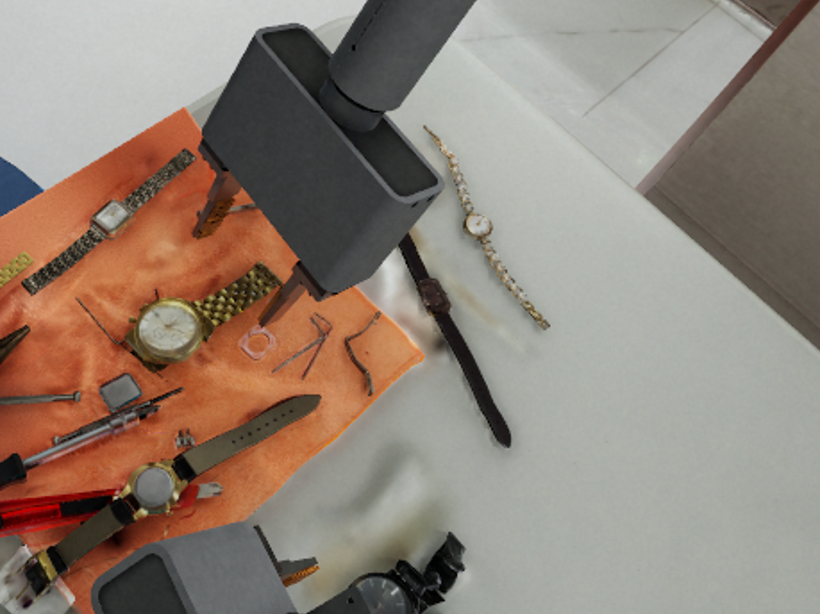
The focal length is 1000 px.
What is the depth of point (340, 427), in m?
0.68
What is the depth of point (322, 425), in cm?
67.9
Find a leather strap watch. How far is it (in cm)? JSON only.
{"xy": [159, 488], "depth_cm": 61.5}
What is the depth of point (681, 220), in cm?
109.5
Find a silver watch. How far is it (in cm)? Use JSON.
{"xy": [113, 216], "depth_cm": 72.8}
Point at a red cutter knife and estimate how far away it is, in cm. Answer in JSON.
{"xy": [61, 507], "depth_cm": 60.7}
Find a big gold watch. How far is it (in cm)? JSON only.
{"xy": [175, 322], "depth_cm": 67.4}
